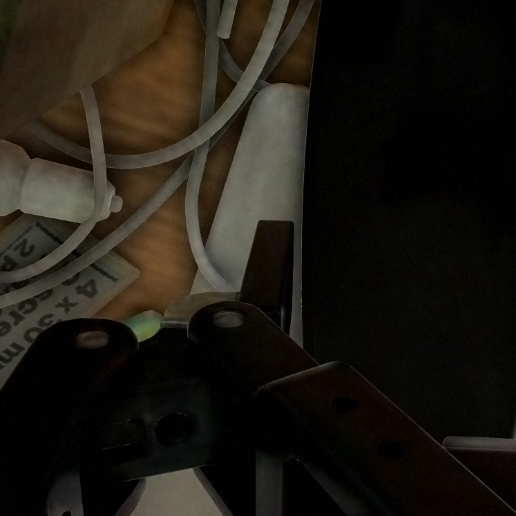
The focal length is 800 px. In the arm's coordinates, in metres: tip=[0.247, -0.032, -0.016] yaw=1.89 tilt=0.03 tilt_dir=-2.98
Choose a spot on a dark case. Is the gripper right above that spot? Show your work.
Dark case: pixel (388, 203)
Where the gripper would land: (456, 216)
Offset right in the image ≈ -0.015 m
Offset up in the image ≈ 0.001 m
Image right, in the arm's axes = (cos(yaw), sin(yaw)) = (cos(1.89), sin(1.89)) = (-0.314, 0.949)
Image up, in the arm's axes = (-sin(yaw), cos(yaw)) = (-0.949, -0.314)
Move = offset right × image right + offset up × image up = -0.015 × (-0.314, 0.949) + 0.001 × (-0.949, -0.314) = (0.004, -0.015) m
New position = tip + move = (0.247, -0.032) + (0.004, -0.015) = (0.251, -0.047) m
Length of the move = √(0.004² + (-0.015)²) = 0.016 m
Lined up (within 0.02 m)? 0.016 < 0.02, so yes
